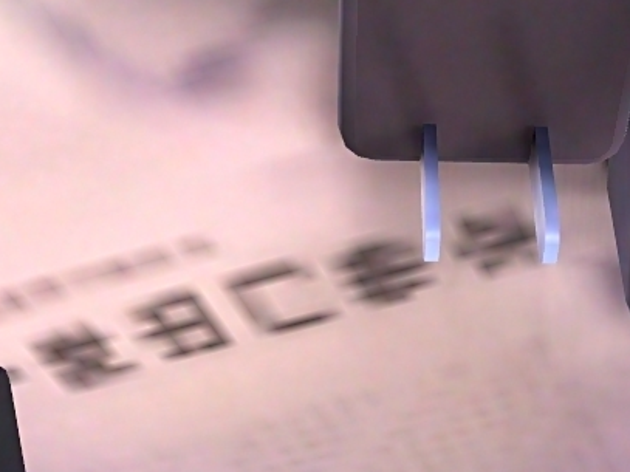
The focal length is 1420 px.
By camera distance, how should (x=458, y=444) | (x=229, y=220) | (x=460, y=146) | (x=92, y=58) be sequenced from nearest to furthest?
(x=460, y=146) < (x=92, y=58) < (x=229, y=220) < (x=458, y=444)

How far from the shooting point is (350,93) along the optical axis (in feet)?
0.519

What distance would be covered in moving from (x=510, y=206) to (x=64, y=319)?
74mm

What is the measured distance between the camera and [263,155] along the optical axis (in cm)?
20.1

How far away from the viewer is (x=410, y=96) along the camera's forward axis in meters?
0.158

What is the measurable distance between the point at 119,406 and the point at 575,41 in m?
0.121

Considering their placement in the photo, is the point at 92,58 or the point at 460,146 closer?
the point at 460,146

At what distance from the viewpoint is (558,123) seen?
0.160 m

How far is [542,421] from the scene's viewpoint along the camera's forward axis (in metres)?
0.244

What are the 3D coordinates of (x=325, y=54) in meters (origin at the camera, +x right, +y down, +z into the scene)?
(0.001, -0.024, 0.188)

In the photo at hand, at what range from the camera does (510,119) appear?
0.524ft

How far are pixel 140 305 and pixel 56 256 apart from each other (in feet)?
0.053

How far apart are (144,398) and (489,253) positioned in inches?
2.63

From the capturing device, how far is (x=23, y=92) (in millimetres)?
194

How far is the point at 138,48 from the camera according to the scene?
0.188 metres

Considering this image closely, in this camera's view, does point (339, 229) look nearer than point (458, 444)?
Yes

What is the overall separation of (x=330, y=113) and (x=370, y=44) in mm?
43

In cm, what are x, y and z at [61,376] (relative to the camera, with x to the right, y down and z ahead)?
(-4.2, 2.3, 23.8)

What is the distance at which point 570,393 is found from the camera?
0.238 meters

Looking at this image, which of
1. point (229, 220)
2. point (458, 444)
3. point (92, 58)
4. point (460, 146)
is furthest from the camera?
point (458, 444)

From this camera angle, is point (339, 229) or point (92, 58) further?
point (339, 229)

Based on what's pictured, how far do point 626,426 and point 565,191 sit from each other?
0.059 meters

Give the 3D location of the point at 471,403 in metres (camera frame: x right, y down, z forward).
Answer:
(0.027, 0.028, 0.241)
